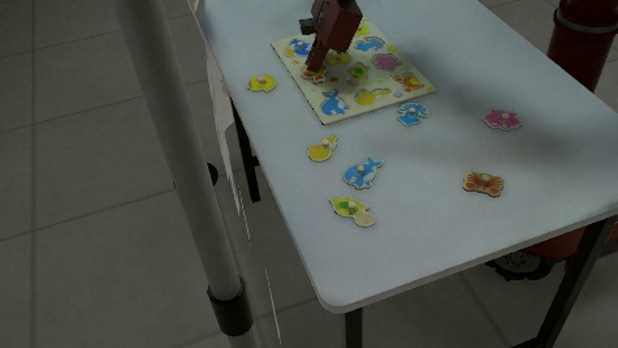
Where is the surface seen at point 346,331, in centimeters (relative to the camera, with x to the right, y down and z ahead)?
(6.0, 25.0, 87.4)

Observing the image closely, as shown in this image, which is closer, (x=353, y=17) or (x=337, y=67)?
(x=353, y=17)

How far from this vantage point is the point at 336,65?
1080 millimetres

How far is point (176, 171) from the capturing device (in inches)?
12.28

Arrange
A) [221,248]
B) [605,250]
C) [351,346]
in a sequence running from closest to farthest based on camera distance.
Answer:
1. [221,248]
2. [351,346]
3. [605,250]

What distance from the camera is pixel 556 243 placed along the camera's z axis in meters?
1.364

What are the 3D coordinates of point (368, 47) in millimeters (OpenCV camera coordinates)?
(122, -258, 1124)

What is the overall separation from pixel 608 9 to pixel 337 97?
2.067 ft

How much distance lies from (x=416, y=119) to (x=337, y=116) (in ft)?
0.453

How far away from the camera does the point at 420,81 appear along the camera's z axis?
3.364 feet

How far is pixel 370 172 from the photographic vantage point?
0.871m

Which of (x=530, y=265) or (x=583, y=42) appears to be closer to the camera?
(x=583, y=42)

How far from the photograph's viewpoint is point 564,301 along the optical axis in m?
1.119

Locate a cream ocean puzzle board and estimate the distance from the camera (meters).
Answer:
[362, 87], 1.023 meters

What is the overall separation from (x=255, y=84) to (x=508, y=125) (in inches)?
18.43

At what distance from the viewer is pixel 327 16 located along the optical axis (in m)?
0.960

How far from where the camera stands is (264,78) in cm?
107.0

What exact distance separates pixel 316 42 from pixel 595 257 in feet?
2.147
